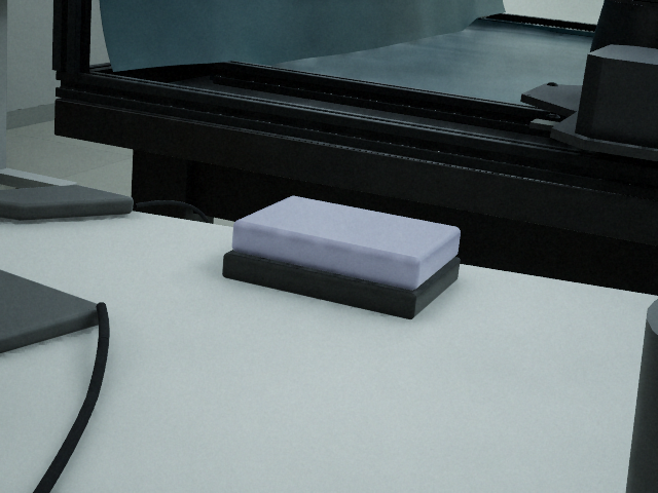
- deeper of the pale lavender block at (265, 239) and pixel (130, 50): Pixel (130, 50)
- pixel (254, 44) to pixel (300, 217) dist: 0.533 metres
- closest to lens, pixel (218, 24) or pixel (300, 217): Pixel (300, 217)
